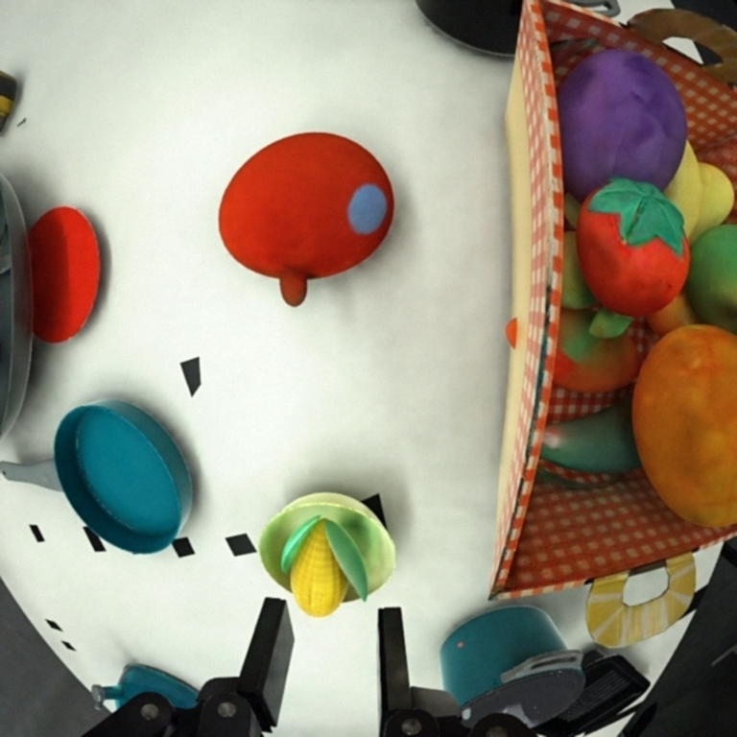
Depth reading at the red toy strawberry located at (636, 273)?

Around 0.097 meters.

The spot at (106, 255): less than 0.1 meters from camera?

No.

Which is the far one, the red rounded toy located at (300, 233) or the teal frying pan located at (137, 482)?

I think the teal frying pan.

